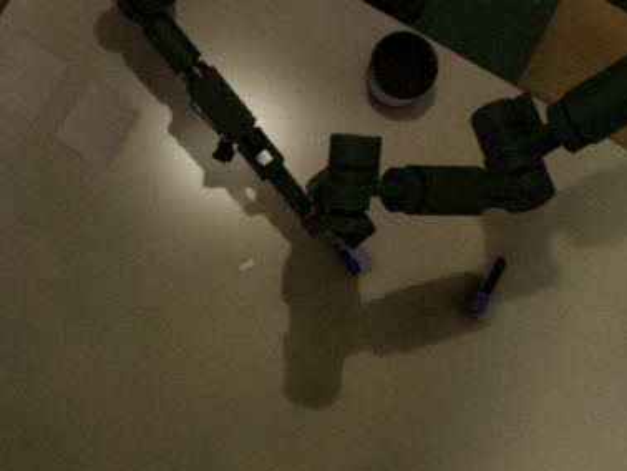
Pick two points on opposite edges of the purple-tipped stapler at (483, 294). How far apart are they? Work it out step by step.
True size ≈ 9.5 cm
Edge pixels: (471, 319), (502, 257)
Apparent size = √((502 − 471)² + (319 − 257)²) = 69 px
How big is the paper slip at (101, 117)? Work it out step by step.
True size ≈ 9.1 cm
Edge pixels: (79, 152), (116, 96)
Apparent size = √((116 − 79)² + (152 − 96)²) = 67 px
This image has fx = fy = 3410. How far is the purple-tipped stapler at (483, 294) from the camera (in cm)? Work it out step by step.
Depth = focal length × true size / apparent size = 3410 × 9.5 / 69 = 469.5 cm
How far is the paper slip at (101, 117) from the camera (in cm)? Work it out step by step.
Depth = focal length × true size / apparent size = 3410 × 9.1 / 67 = 463.1 cm
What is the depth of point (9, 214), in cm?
453.4
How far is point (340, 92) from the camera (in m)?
4.612
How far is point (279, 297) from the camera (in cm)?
456.5
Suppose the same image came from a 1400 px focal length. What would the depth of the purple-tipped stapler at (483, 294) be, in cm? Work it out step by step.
Depth = focal length × true size / apparent size = 1400 × 9.5 / 69 = 192.8 cm
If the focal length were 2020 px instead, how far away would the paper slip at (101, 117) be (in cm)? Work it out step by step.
Depth = focal length × true size / apparent size = 2020 × 9.1 / 67 = 274.4 cm
